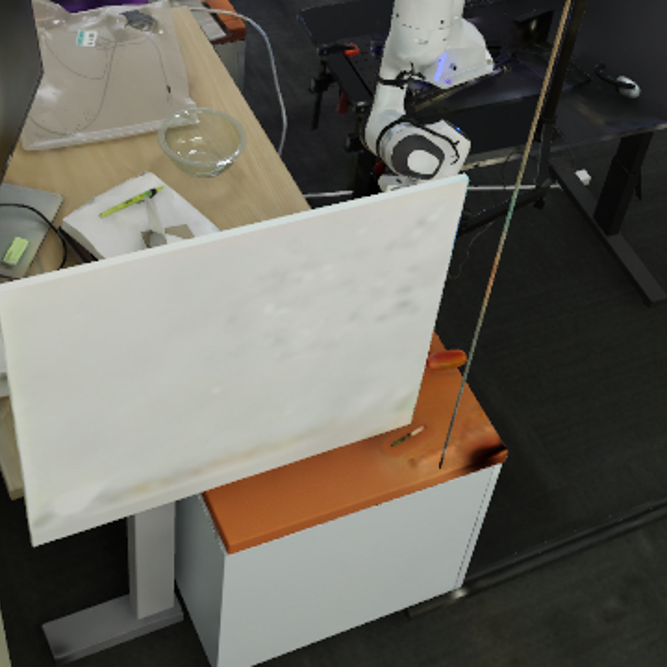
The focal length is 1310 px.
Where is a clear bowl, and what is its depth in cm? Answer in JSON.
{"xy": [215, 141], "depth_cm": 273.4}
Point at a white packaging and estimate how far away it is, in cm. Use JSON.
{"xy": [125, 232], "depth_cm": 248.4}
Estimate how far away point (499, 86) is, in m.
3.007
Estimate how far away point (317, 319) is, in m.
2.109
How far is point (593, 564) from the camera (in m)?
3.091
